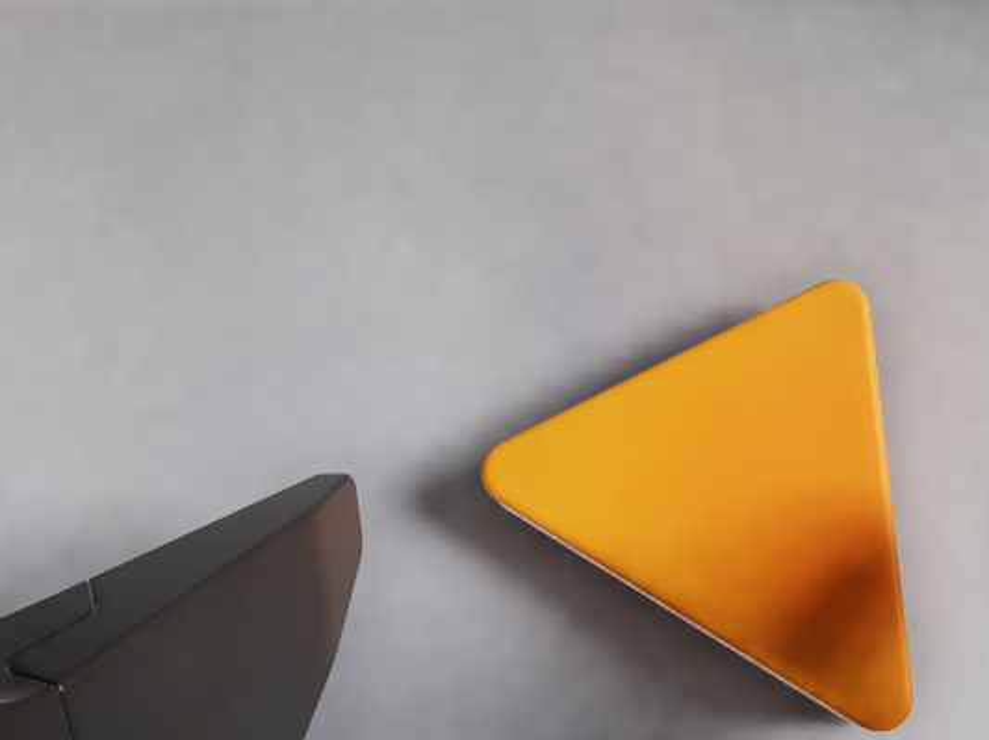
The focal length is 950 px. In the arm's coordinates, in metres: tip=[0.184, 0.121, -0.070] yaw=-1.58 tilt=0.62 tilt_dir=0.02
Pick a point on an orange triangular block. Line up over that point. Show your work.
Orange triangular block: pixel (670, 459)
Where the gripper would land: (686, 524)
Offset right in the picture ≈ -0.002 m
Offset up in the picture ≈ 0.009 m
Picture right, in the arm's axes = (cos(yaw), sin(yaw)) = (cos(-1.58), sin(-1.58)) = (-0.009, -1.000)
Picture up, in the arm's axes = (-sin(yaw), cos(yaw)) = (1.000, -0.009)
Move = offset right × picture right + offset up × picture up = -0.002 × (-0.009, -1.000) + 0.009 × (1.000, -0.009) = (0.009, 0.002) m
New position = tip + move = (0.184, 0.121) + (0.009, 0.002) = (0.193, 0.123) m
Length of the move = √(0.009² + 0.002²) = 0.009 m
Lined up before the move (within 0.02 m)? 0.009 < 0.02, so yes
